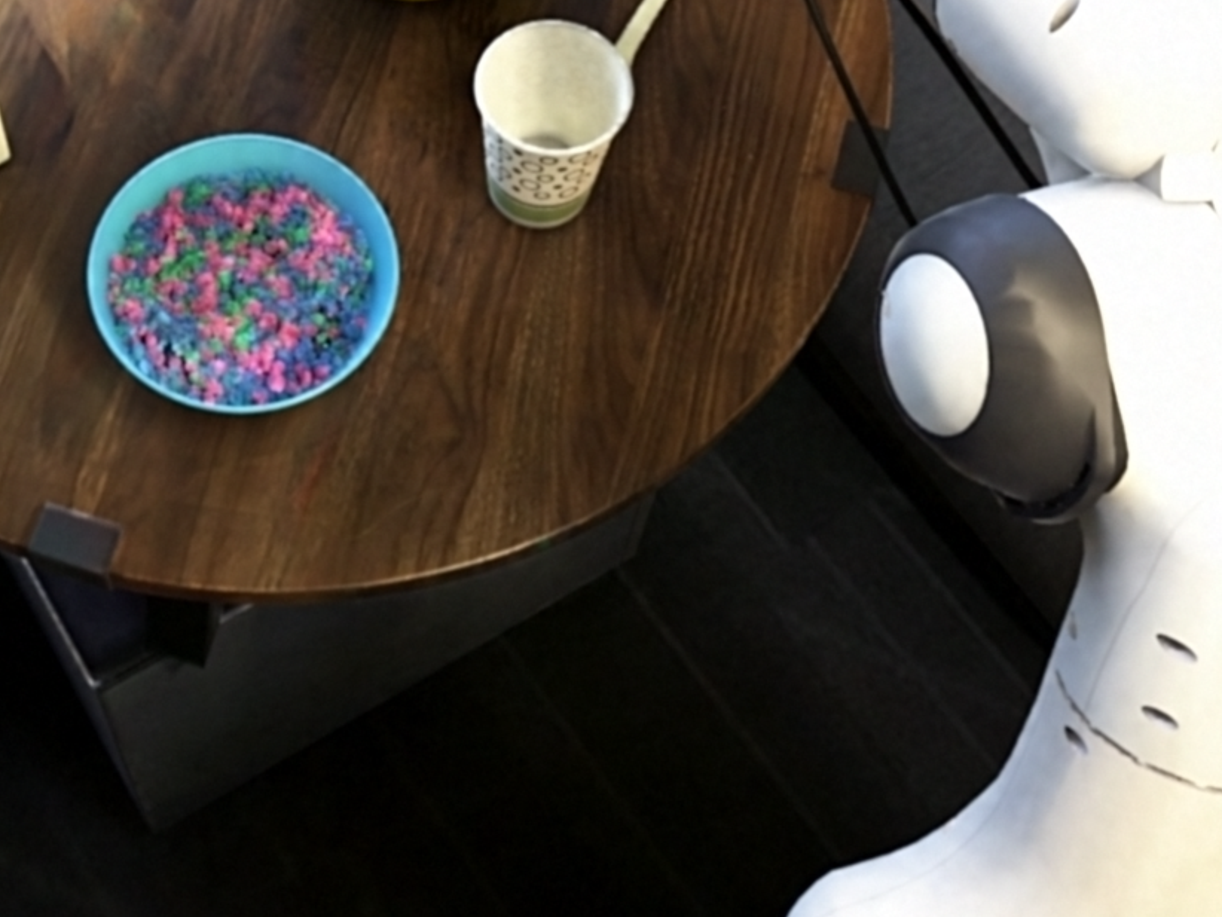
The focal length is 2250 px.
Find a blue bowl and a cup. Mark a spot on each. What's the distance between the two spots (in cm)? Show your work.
Blue bowl: at (167, 171), depth: about 130.2 cm
Cup: at (546, 147), depth: about 136.5 cm
Gap across the image: about 22.7 cm
Depth gap = 136.5 - 130.2 = 6.3 cm
Total distance = sqrt(gap across the image^2 + depth gap^2) = sqrt(22.7^2 + 6.3^2) = 23.6 cm
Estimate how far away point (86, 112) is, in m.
1.388
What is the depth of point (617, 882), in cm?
219.3
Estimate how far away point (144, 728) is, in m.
1.836
